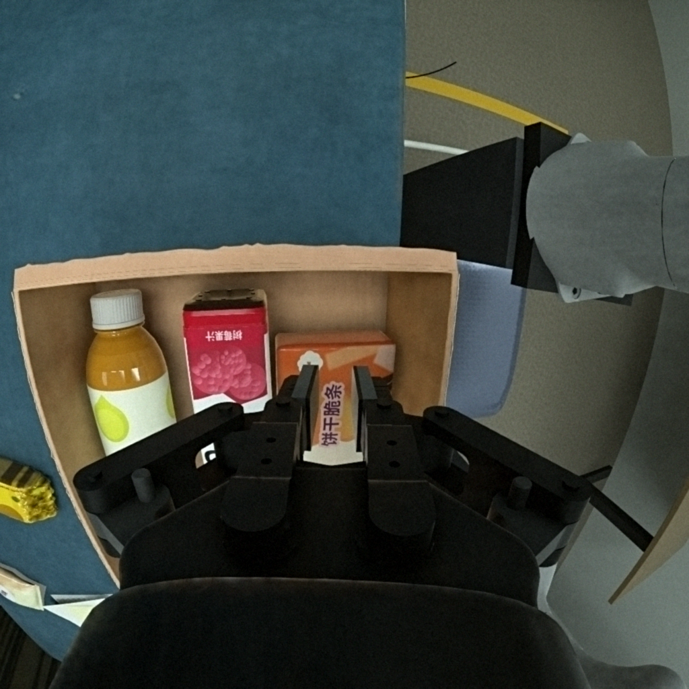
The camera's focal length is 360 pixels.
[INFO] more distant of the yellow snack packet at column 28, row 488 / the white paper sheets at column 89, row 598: white paper sheets
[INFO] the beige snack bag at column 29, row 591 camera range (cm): 30.0
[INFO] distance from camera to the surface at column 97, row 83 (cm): 19.4
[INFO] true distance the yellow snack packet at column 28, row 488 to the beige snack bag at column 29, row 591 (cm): 28.5
